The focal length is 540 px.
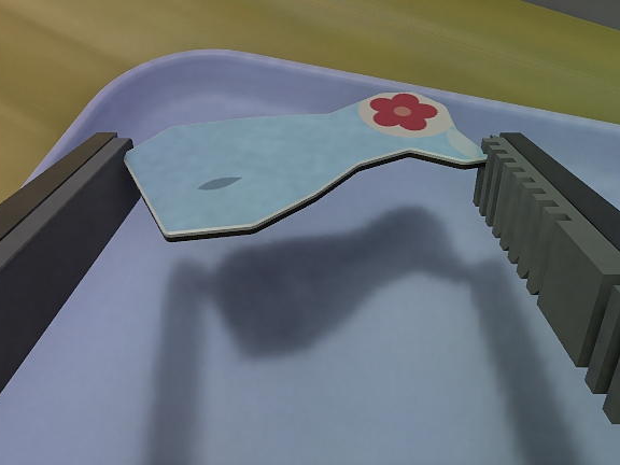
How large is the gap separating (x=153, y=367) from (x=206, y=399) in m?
0.013

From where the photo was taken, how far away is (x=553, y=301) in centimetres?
6.4

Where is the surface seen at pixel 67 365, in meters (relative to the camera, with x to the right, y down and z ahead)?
(-0.050, 0.028, 0.112)

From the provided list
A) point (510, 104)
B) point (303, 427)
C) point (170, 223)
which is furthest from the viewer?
point (510, 104)

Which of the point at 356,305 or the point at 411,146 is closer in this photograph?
the point at 411,146

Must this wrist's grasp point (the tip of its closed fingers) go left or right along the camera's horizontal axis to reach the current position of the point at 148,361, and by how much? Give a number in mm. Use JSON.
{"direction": "left", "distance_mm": 33}

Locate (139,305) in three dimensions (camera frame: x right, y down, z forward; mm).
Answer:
(-38, 16, 120)

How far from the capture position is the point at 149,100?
15.3cm

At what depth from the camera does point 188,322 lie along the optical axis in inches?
4.61

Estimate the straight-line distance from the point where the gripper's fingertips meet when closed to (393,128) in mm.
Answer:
17

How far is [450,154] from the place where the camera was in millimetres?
91

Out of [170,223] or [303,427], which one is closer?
[170,223]

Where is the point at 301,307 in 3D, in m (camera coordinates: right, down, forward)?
(-0.002, 0.016, 0.119)

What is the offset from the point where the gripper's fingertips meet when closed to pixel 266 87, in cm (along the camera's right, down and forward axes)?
(-1.2, -3.0, 5.7)

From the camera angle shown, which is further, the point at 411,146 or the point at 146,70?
the point at 146,70

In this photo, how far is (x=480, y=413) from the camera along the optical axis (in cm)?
10.5

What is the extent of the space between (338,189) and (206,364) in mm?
54

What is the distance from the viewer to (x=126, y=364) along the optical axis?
4.40 inches

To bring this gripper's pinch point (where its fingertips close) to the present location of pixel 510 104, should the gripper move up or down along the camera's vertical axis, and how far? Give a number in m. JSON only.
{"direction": "up", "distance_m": 0.021}

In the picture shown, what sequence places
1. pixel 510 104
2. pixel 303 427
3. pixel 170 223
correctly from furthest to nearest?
pixel 510 104
pixel 303 427
pixel 170 223

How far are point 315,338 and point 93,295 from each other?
51 millimetres

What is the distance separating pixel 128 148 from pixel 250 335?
4.7 centimetres

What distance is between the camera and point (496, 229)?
0.085m

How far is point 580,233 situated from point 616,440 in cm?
6.3

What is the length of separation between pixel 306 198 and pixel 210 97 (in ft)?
0.281

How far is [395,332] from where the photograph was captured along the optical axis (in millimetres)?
115

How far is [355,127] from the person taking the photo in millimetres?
97
